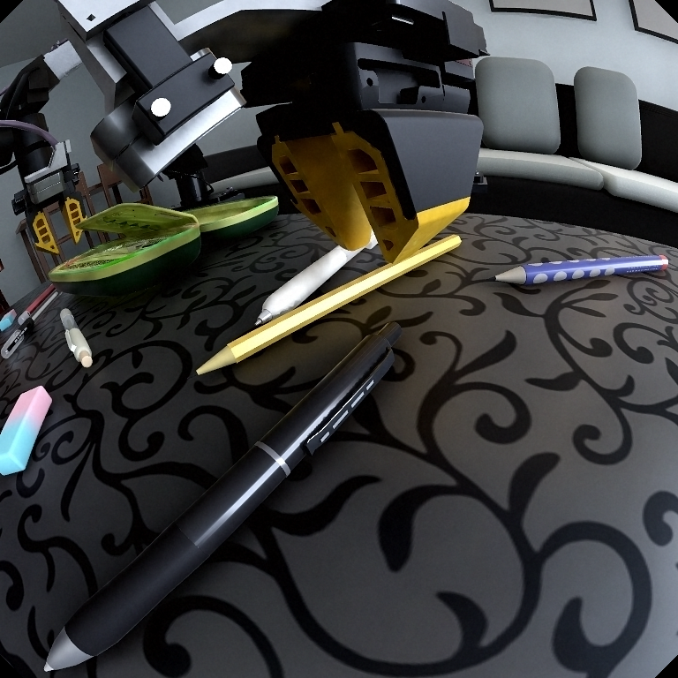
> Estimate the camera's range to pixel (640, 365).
~8.2cm
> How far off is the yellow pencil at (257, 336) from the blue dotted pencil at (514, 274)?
~11.9cm
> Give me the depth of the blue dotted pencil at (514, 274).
~13.3cm
